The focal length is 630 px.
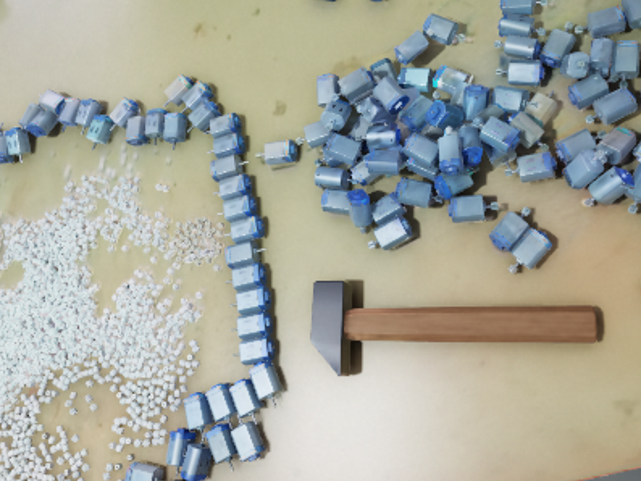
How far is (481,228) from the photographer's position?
1.564ft

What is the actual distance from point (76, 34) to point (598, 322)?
0.578 m

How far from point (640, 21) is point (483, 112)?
0.134 metres

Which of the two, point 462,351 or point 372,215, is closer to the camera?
point 462,351

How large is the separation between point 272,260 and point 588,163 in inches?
10.22

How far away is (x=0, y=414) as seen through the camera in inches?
23.44

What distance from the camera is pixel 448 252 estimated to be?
1.583 feet

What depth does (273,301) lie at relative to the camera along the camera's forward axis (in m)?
0.526

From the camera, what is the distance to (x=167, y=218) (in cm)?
57.5

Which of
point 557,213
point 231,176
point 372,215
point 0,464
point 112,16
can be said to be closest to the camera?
point 557,213

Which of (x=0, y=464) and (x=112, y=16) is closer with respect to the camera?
(x=0, y=464)

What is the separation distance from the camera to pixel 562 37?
46.6cm

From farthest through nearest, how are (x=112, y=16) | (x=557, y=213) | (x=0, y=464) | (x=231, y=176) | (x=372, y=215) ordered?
(x=112, y=16)
(x=0, y=464)
(x=231, y=176)
(x=372, y=215)
(x=557, y=213)

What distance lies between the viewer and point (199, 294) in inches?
21.54

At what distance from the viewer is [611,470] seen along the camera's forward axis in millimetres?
416

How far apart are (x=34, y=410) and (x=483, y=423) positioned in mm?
386

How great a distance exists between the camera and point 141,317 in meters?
0.565

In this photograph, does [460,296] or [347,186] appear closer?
[460,296]

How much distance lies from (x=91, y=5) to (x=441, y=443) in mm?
558

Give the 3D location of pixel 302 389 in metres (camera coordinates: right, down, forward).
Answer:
(-0.013, 0.115, 0.502)

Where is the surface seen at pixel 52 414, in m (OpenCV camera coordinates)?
(-0.232, 0.150, 0.580)

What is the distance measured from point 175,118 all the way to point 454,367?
0.330 metres

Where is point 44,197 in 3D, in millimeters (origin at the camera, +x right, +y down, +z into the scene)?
(-270, -43, 637)
